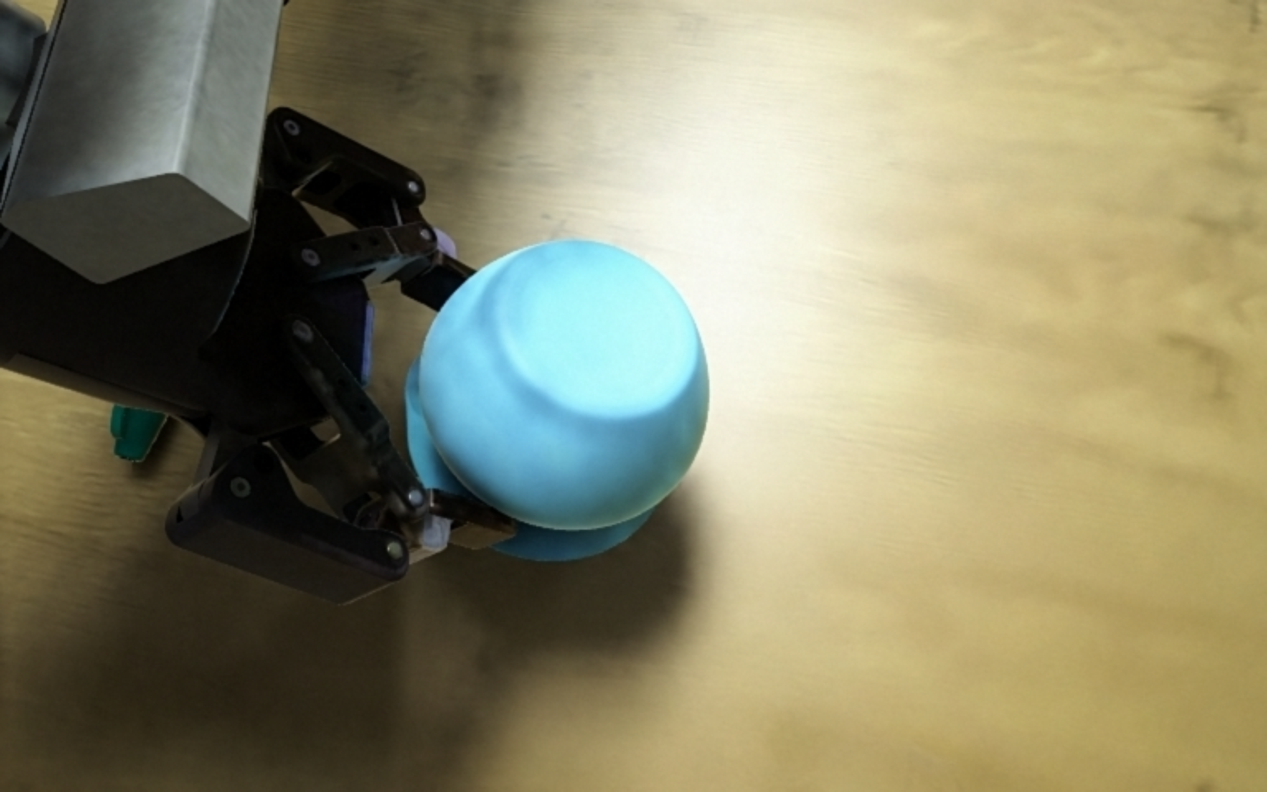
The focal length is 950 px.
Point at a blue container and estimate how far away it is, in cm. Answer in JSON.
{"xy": [568, 345], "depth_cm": 28.8}
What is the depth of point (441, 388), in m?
0.30
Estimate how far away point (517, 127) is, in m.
0.46
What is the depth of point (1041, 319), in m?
0.42
